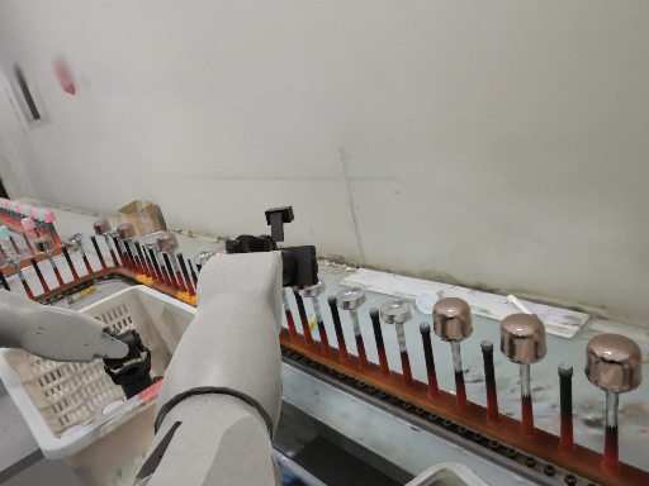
Which has the larger distance to the camera, the white round holder at pixel (425, 300) or the red pin conveyor at pixel (510, 434)? Answer in JSON.
Answer:
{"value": "white round holder"}
What is the distance between the camera and the spot at (176, 332), in metres? Answer in JSON.
Answer:
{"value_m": 1.097}
Work out how far the bronze cap at pixel (454, 315) is from the camera's viewpoint. [metres] Answer in JSON.
Answer:
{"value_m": 0.634}
Which is at less depth: the spot at (50, 328) or the spot at (522, 346)? Answer in JSON.
Answer:
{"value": "spot at (522, 346)"}
